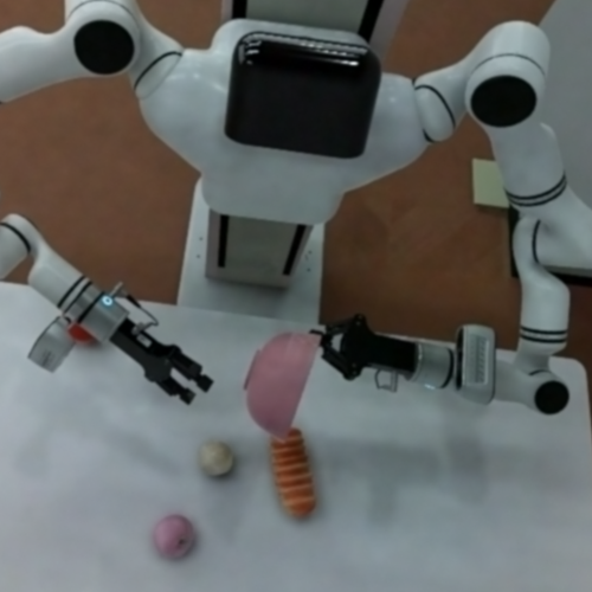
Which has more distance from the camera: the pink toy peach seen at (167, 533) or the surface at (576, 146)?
Looks like the surface at (576, 146).
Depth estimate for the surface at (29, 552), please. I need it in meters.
That's 0.992 m.
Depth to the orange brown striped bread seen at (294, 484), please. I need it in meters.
About 1.050 m.
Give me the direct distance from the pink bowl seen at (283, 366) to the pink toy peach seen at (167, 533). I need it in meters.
Somewhere around 0.402 m.
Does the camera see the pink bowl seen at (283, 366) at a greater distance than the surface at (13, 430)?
no
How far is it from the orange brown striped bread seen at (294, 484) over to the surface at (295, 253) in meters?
It comes to 0.588 m.
